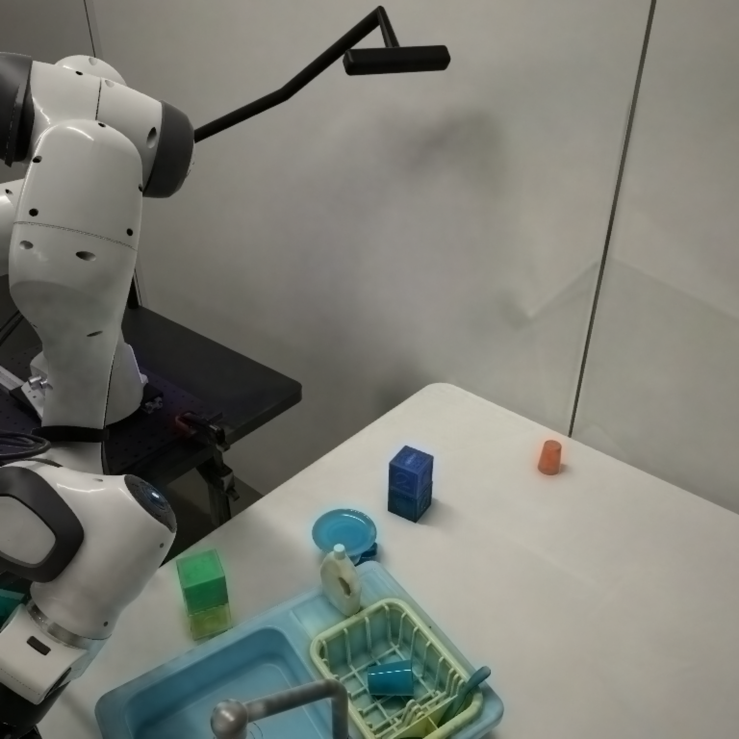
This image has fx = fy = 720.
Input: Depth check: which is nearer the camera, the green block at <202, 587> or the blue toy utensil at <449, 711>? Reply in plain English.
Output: The closer one is the blue toy utensil.
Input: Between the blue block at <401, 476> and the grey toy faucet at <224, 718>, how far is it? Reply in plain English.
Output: approx 59.9 cm
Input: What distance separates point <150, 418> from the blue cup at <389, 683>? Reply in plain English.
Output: I get 60.8 cm.
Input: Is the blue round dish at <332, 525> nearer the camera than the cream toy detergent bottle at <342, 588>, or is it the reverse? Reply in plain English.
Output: The cream toy detergent bottle is closer.
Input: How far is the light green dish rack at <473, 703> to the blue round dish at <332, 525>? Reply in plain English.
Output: They're about 38.1 cm apart.
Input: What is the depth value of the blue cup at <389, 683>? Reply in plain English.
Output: Depth: 85.4 cm.
